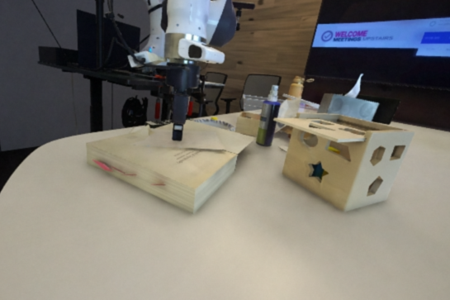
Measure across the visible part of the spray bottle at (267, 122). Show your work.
True size ≈ 13.8 cm
Endpoints: (263, 146), (272, 101)
Size in the image = sqrt((272 - 263)^2 + (146 - 101)^2) = 46 px
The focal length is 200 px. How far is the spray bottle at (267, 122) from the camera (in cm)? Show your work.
Depth = focal length * true size / size in the image = 200 * 13.8 / 46 = 60.0 cm
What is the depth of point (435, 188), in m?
0.484
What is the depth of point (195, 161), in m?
0.366
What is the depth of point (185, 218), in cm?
28.5
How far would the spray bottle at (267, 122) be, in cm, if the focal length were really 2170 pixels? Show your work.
Depth = focal length * true size / size in the image = 2170 * 13.8 / 46 = 651.0 cm
